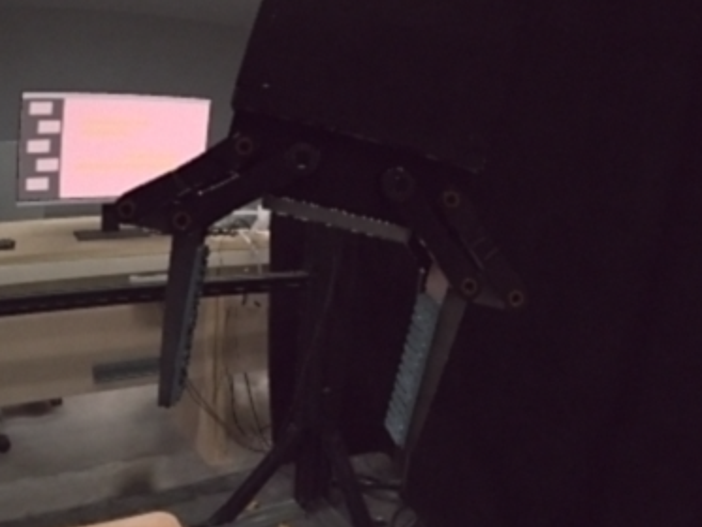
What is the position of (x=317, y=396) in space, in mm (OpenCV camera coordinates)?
(-92, 351, 1433)

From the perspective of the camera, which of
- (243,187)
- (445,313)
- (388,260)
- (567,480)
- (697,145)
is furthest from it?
(388,260)

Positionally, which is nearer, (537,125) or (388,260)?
(537,125)

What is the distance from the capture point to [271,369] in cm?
144.8

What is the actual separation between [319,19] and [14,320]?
142.0 centimetres

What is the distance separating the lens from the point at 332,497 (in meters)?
1.583

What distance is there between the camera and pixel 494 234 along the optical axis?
121.7 centimetres

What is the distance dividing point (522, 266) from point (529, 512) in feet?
1.792

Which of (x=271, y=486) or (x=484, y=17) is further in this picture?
(x=271, y=486)

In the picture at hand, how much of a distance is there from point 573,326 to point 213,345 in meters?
1.049

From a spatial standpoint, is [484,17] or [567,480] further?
[567,480]

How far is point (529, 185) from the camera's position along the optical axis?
1121mm

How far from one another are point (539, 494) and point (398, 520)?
57.5cm

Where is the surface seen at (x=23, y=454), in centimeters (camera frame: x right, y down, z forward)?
(-114.1, 61.3, 158.0)

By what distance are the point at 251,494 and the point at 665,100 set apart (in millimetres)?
1359

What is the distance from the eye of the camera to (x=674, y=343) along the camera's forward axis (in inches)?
34.91

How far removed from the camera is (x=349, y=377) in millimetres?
1605

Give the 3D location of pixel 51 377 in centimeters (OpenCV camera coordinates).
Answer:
(-83.9, 29.1, 135.6)

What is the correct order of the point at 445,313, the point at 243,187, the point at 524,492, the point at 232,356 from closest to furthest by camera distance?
the point at 243,187, the point at 445,313, the point at 524,492, the point at 232,356

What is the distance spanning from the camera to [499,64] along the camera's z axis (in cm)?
19.1

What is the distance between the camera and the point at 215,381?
165.5 centimetres

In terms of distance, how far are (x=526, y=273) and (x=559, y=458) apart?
392 mm

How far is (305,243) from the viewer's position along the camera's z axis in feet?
4.503
